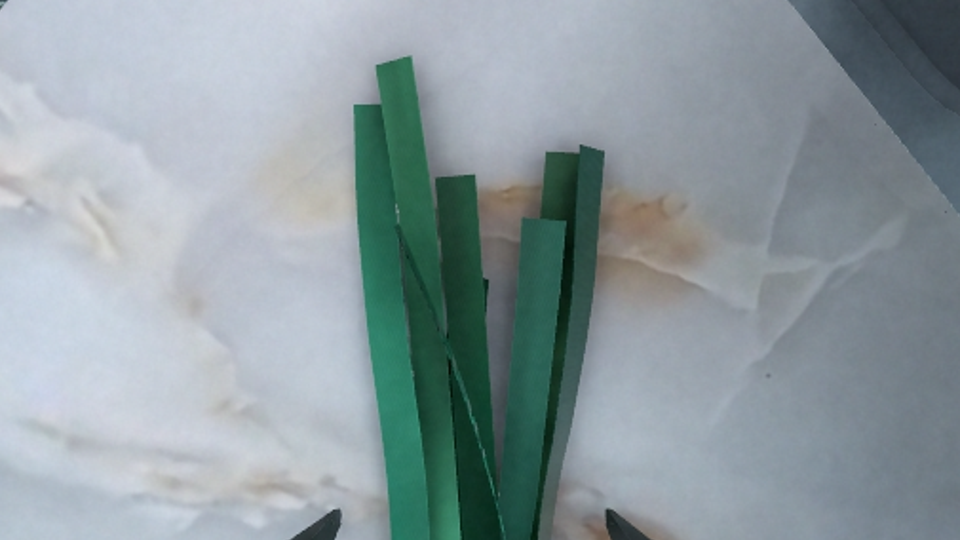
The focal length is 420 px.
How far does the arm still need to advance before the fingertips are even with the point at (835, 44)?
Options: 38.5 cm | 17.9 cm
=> 17.9 cm
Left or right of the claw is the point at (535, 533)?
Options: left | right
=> right
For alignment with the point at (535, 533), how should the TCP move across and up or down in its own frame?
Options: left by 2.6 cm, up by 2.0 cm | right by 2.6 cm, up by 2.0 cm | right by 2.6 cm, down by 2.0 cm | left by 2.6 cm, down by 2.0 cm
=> right by 2.6 cm, down by 2.0 cm
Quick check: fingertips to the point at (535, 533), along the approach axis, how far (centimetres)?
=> 0.8 cm
